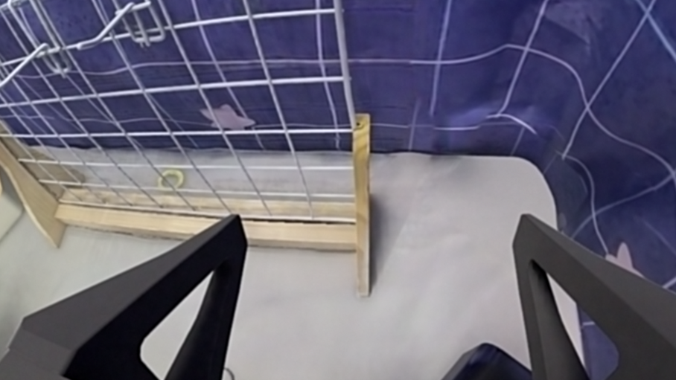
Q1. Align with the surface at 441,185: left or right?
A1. My answer: right.

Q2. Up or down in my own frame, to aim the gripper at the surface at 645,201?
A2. Move down.

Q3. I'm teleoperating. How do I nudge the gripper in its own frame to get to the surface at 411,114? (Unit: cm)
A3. Shift 3.1cm right, 9.6cm down and 29.5cm forward.

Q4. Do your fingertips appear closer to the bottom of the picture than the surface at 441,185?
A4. Yes.

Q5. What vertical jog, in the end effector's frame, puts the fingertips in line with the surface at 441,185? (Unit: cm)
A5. Move the gripper 19.4cm down.

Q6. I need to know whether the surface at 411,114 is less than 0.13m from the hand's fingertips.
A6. No.

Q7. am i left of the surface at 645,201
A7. Yes.

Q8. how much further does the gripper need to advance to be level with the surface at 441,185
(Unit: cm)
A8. Roughly 29.5cm ahead of the tips.

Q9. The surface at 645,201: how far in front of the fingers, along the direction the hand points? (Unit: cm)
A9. 12.6cm forward.

